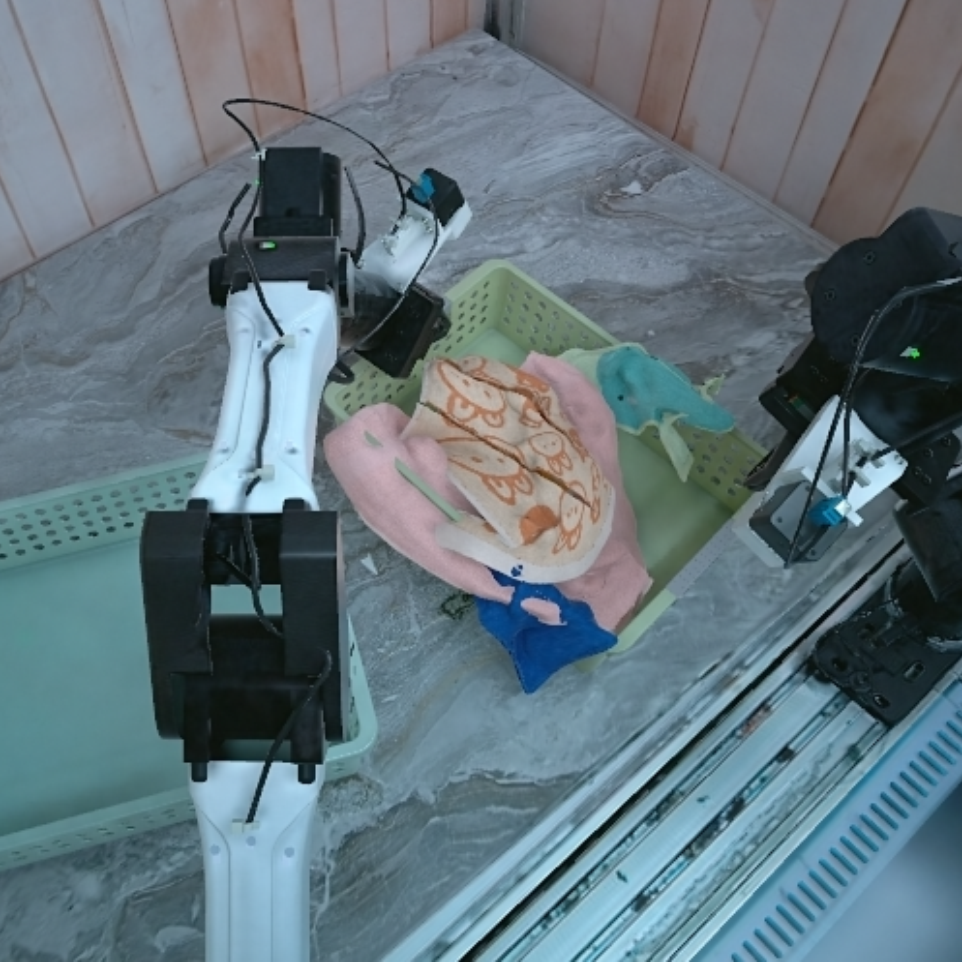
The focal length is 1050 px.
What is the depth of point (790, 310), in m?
0.967
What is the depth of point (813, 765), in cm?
73.0
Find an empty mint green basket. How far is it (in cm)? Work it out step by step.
Pixel: (62, 721)
Endpoints: (21, 864), (32, 493)
Apparent size = sqrt((32 - 21)**2 + (864 - 493)**2) = 371 px
Real size ~ 25.8 cm
Depth = focal length * real size / apparent size = 1050 * 25.8 / 371 = 73.0 cm
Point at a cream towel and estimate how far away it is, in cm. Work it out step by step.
Pixel: (511, 484)
Endpoints: (406, 426), (613, 514)
Apparent size = sqrt((613 - 406)**2 + (514 - 426)**2) = 225 px
Real size ~ 16.4 cm
Depth = focal length * real size / apparent size = 1050 * 16.4 / 225 = 76.5 cm
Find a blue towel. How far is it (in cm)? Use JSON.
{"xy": [527, 643], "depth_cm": 73.6}
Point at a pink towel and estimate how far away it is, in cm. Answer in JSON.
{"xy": [359, 457], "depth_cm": 77.2}
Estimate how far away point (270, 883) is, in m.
0.494
